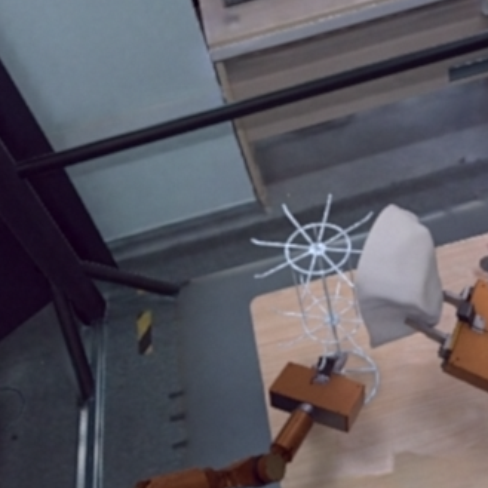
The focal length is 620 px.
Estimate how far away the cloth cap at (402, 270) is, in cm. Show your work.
Physical span ≈ 13.2 cm
Opposite edges: (354, 283), (437, 262)
Span in pixels = √((437 − 354)² + (283 − 262)²) = 86 px
Depth = focal length × physical span ÷ span in pixels = 620 × 13.2 ÷ 86 = 95.2 cm
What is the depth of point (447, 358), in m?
0.944
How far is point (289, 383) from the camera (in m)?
1.127
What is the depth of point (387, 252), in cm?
92.0
